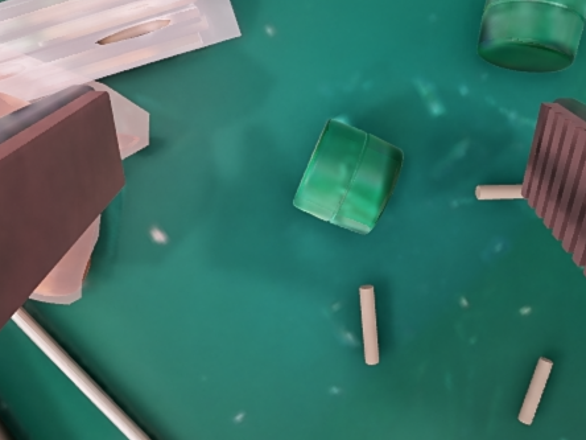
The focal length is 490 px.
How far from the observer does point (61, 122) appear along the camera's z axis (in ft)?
0.258

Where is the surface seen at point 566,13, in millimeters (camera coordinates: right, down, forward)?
(84, -63, 143)

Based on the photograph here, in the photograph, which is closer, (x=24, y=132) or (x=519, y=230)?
(x=24, y=132)

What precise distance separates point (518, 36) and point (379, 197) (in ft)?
0.216

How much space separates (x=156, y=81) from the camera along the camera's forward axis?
175 millimetres

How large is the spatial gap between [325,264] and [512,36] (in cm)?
10.1

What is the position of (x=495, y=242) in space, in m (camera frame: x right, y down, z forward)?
(0.079, 0.009, 0.187)

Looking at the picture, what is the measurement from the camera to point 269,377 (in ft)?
0.635

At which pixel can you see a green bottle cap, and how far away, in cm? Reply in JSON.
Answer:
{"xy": [533, 29], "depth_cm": 14.4}

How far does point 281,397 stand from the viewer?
0.195m

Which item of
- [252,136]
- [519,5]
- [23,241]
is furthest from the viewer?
[252,136]

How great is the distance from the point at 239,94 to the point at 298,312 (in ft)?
0.274

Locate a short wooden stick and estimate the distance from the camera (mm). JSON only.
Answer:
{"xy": [368, 324], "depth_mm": 185}

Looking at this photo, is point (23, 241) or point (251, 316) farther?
point (251, 316)

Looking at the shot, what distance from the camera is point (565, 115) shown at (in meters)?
0.082

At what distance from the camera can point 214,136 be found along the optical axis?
179mm

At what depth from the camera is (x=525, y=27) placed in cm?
14.5

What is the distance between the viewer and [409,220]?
185 mm

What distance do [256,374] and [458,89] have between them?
0.132 metres
